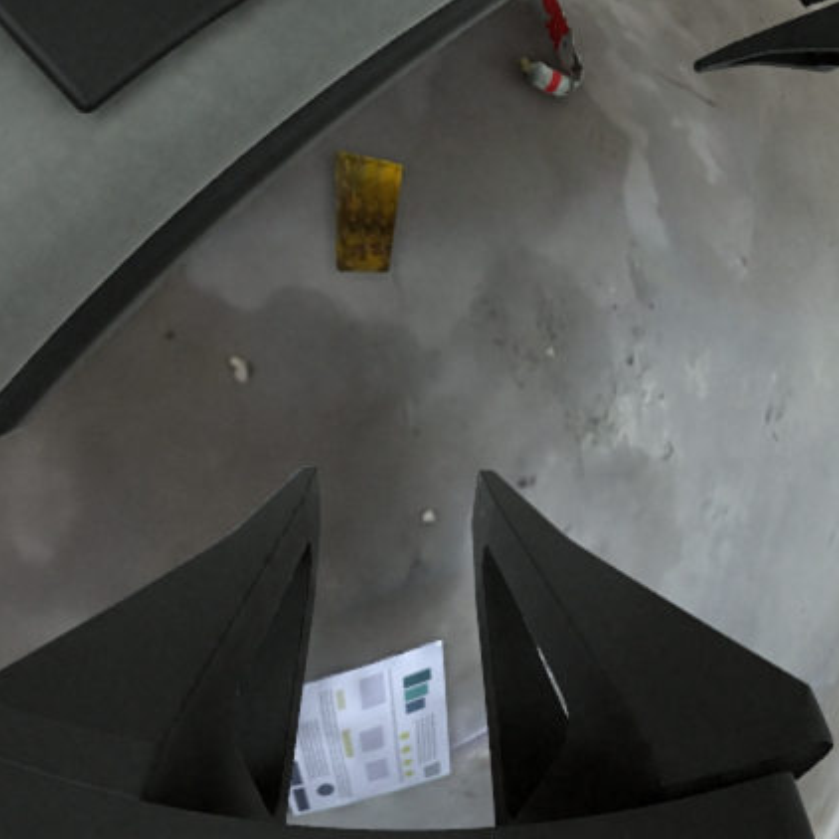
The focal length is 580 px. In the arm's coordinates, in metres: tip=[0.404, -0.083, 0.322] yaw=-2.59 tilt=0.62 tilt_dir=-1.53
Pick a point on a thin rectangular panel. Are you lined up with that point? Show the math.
Thin rectangular panel: pixel (374, 197)
Going straight down, the gripper lands at: (251, 410)
Gap right in the image ≈ 0.082 m
Gap up in the image ≈ 0.154 m
Image right, in the arm's axes = (cos(yaw), sin(yaw)) = (cos(-2.59), sin(-2.59)) = (-0.852, -0.524)
Image up, in the arm's axes = (-sin(yaw), cos(yaw)) = (0.524, -0.852)
Move = gap right × image right + gap up × image up = 0.082 × (-0.852, -0.524) + 0.154 × (0.524, -0.852) = (0.011, -0.174) m
Target = tip + move = (0.404, -0.083) + (0.011, -0.174) = (0.415, -0.257) m
Distance to move = √(0.011² + (-0.174)²) = 0.174 m
Lined up (within 0.02 m)? 0.174 ≥ 0.02, so no
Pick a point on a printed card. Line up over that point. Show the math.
Printed card: pixel (392, 716)
Going straight down, the gripper lands at: (251, 410)
Gap right in the image ≈ 0.105 m
Gap up in the image ≈ -0.245 m
Image right, in the arm's axes = (cos(yaw), sin(yaw)) = (cos(-2.59), sin(-2.59)) = (-0.852, -0.524)
Image up, in the arm's axes = (-sin(yaw), cos(yaw)) = (0.524, -0.852)
Move = gap right × image right + gap up × image up = 0.105 × (-0.852, -0.524) + (-0.245) × (0.524, -0.852) = (-0.218, 0.154) m
Target = tip + move = (0.404, -0.083) + (-0.218, 0.154) = (0.186, 0.071) m
Distance to move = √((-0.218)² + 0.154²) = 0.267 m
Lined up already (within 0.02 m)? 0.267 ≥ 0.02, so no
